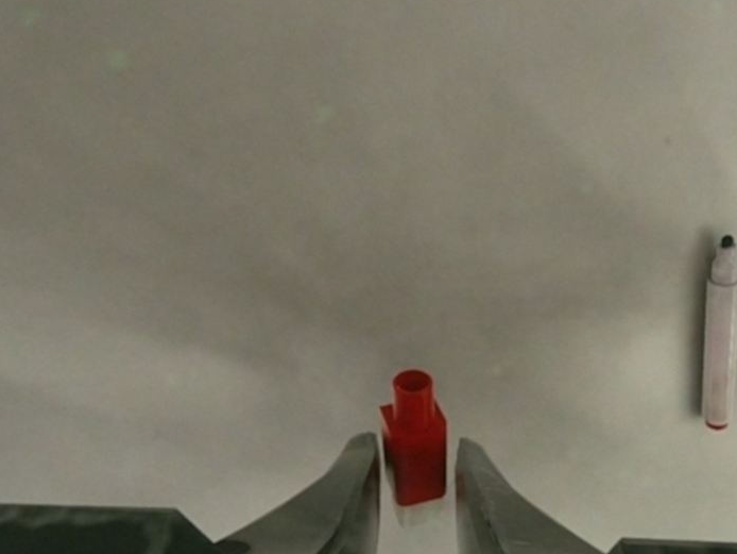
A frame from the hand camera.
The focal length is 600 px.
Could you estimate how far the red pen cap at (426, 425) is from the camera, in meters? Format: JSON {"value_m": 0.130}
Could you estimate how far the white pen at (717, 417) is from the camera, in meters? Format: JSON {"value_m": 0.217}
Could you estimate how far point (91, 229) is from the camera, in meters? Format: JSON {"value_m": 0.129}
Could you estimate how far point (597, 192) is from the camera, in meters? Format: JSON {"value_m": 0.163}
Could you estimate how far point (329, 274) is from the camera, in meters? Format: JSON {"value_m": 0.152}
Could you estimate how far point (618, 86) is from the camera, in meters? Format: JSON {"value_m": 0.149}
